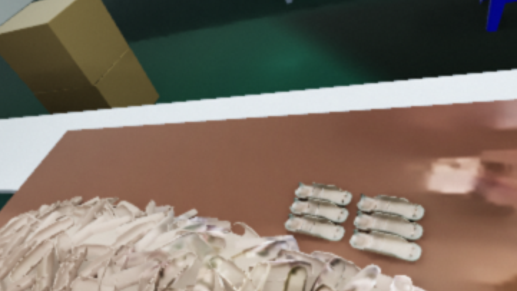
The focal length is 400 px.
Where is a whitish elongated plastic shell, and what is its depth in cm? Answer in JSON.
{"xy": [387, 220], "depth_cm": 56.8}
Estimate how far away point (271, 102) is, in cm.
88.3
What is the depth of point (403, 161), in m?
0.637
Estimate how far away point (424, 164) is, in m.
0.619
